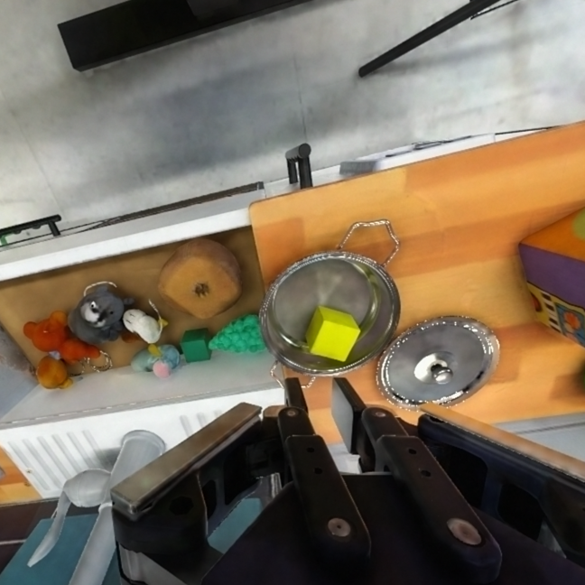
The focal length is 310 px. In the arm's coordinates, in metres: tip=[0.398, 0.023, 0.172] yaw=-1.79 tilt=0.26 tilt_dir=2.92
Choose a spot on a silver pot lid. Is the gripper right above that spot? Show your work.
Silver pot lid: at (412, 365)
Spot straight below the gripper: (295, 312)
Offset right in the image: about 0.103 m
Offset up in the image: about -0.051 m
Image right, in the arm's axes = (cos(yaw), sin(yaw)) = (cos(-1.79), sin(-1.79)) = (-0.217, -0.976)
Image up, in the arm's axes = (-sin(yaw), cos(yaw)) = (0.976, -0.217)
Move = offset right * image right + offset up * image up = 0.103 * (-0.217, -0.976) + (-0.051) * (0.976, -0.217) = (-0.072, -0.089) m
Target = tip + move = (0.398, 0.023) + (-0.072, -0.089) = (0.326, -0.066) m
Length of the move = sqrt((-0.072)^2 + (-0.089)^2) = 0.114 m
Lined up (within 0.02 m)? 0.114 >= 0.02, so no
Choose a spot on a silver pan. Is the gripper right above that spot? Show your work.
Silver pan: at (358, 277)
Spot straight below the gripper: (295, 312)
Offset right in the image: about 0.047 m
Offset up in the image: about 0.029 m
Image right, in the arm's axes = (cos(yaw), sin(yaw)) = (cos(-1.79), sin(-1.79)) = (-0.217, -0.976)
Image up, in the arm's axes = (-sin(yaw), cos(yaw)) = (0.976, -0.217)
Move = offset right * image right + offset up * image up = 0.047 * (-0.217, -0.976) + 0.029 * (0.976, -0.217) = (0.018, -0.052) m
Target = tip + move = (0.398, 0.023) + (0.018, -0.052) = (0.416, -0.029) m
Length of the move = sqrt(0.018^2 + (-0.052)^2) = 0.055 m
Lined up (within 0.02 m)? 0.055 >= 0.02, so no
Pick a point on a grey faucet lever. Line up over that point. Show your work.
Grey faucet lever: at (91, 494)
Spot straight below the gripper: (295, 312)
Offset right in the image: about -0.184 m
Offset up in the image: about -0.155 m
Image right, in the arm's axes = (cos(yaw), sin(yaw)) = (cos(-1.79), sin(-1.79)) = (-0.217, -0.976)
Image up, in the arm's axes = (-sin(yaw), cos(yaw)) = (0.976, -0.217)
Move = offset right * image right + offset up * image up = -0.184 * (-0.217, -0.976) + (-0.155) * (0.976, -0.217) = (-0.111, 0.213) m
Target = tip + move = (0.398, 0.023) + (-0.111, 0.213) = (0.287, 0.236) m
Length of the move = sqrt((-0.111)^2 + 0.213^2) = 0.240 m
Lined up before the move (within 0.02 m)? 0.240 >= 0.02, so no
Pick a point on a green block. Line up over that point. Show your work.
Green block: at (196, 350)
Spot straight below the gripper: (295, 312)
Offset right in the image: about -0.104 m
Offset up in the image: about -0.085 m
Image right, in the arm's axes = (cos(yaw), sin(yaw)) = (cos(-1.79), sin(-1.79)) = (-0.217, -0.976)
Image up, in the arm's axes = (-sin(yaw), cos(yaw)) = (0.976, -0.217)
Move = offset right * image right + offset up * image up = -0.104 * (-0.217, -0.976) + (-0.085) * (0.976, -0.217) = (-0.060, 0.120) m
Target = tip + move = (0.398, 0.023) + (-0.060, 0.120) = (0.338, 0.143) m
Length of the move = sqrt((-0.060)^2 + 0.120^2) = 0.134 m
Lined up before the move (within 0.02 m)? 0.134 >= 0.02, so no
